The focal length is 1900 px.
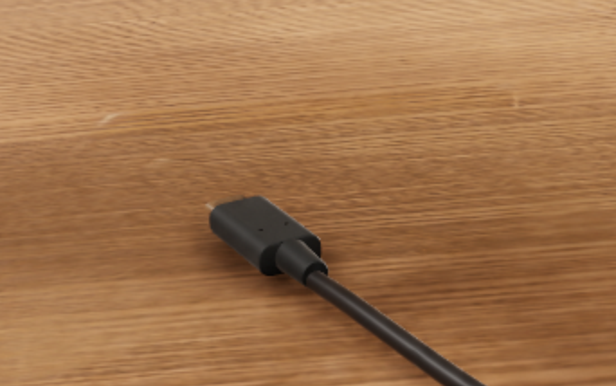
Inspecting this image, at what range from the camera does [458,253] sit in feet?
1.09

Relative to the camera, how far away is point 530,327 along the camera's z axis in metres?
0.30

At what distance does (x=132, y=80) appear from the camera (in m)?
0.44

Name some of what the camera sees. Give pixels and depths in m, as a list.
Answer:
- black charging plug (231,215): 0.337 m

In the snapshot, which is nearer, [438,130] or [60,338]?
[60,338]

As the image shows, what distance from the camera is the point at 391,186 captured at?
36.4 centimetres

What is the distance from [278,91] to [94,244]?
89mm

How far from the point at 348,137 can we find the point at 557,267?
3.14 inches

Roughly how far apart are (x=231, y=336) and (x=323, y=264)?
0.072 feet

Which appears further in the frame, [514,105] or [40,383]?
[514,105]

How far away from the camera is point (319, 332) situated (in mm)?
306

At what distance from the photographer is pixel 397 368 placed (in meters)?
0.29

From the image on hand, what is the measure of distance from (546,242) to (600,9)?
0.477 ft

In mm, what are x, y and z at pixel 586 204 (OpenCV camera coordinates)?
(51, 2, 349)

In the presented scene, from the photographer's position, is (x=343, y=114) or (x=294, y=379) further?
(x=343, y=114)

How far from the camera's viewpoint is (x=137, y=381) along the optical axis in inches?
11.57

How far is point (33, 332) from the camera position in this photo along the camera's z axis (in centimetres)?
31.3

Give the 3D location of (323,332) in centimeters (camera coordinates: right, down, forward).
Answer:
(0.2, 2.2, 30.6)
